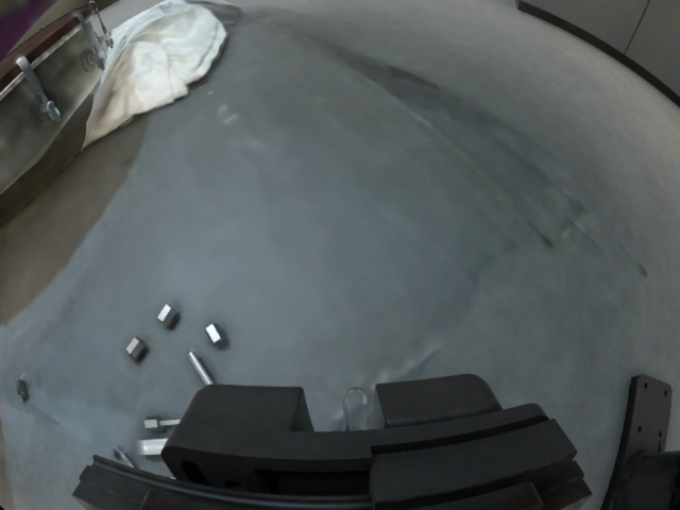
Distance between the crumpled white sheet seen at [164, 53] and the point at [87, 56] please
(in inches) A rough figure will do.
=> roughly 5in
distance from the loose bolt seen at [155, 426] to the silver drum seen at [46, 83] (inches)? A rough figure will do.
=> roughly 14in
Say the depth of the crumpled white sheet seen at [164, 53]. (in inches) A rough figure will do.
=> roughly 13in
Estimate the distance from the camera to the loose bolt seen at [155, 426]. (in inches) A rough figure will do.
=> roughly 6in
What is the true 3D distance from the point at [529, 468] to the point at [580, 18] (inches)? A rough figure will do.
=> roughly 45in
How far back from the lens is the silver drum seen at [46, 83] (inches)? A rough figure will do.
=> roughly 7in
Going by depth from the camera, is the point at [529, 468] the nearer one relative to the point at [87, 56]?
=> yes
